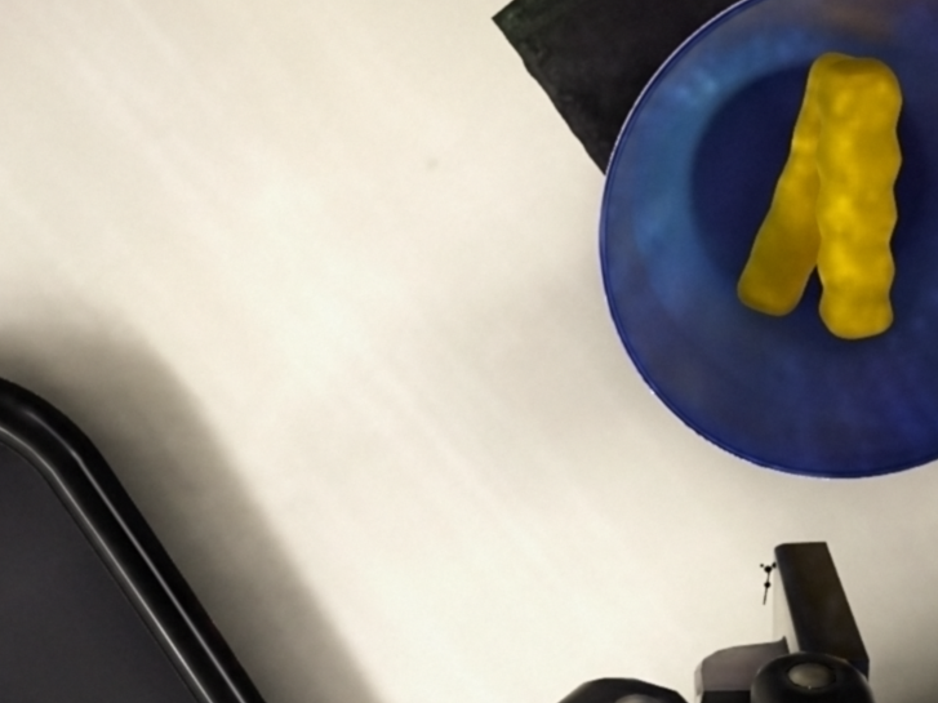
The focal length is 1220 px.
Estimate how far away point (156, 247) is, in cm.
27.3
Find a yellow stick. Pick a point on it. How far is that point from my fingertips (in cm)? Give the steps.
Where the fingertips would meet: pixel (888, 609), depth ≈ 17.1 cm
Yellow stick: pixel (863, 89), depth ≈ 20.7 cm
Forward = object depth - fingertip depth = 20.7 - 17.1 = 3.6 cm
Right of the fingertips ≈ 0.4 cm
Down from the fingertips ≈ -8.4 cm
Total distance = √(forward² + right² + down²) = √(3.6² + 0.4² + (-8.4)²) = 9.1 cm
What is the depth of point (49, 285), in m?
0.277
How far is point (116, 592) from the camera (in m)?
0.299
